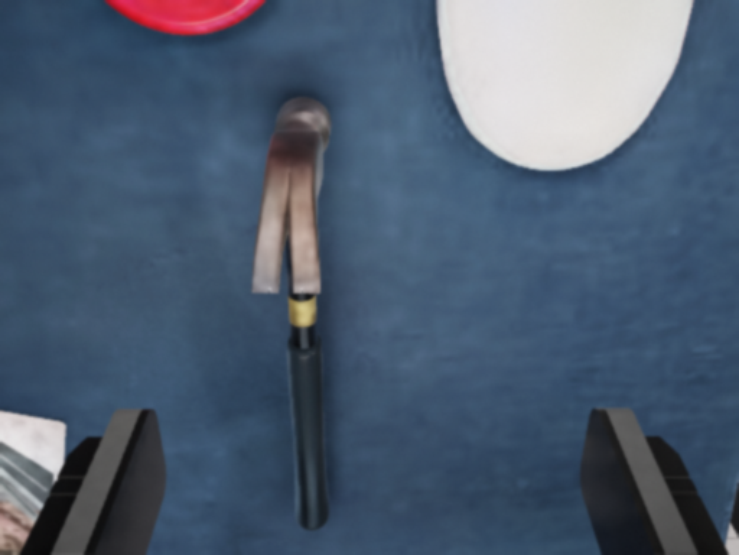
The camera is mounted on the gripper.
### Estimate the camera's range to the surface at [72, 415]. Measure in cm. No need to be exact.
~43 cm

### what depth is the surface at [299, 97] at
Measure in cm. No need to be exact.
~34 cm

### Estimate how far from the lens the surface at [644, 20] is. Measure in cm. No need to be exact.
~32 cm

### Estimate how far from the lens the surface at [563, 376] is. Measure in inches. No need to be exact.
~16 in

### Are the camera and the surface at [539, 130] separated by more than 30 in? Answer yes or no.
no

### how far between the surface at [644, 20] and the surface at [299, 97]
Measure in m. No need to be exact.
~0.15 m

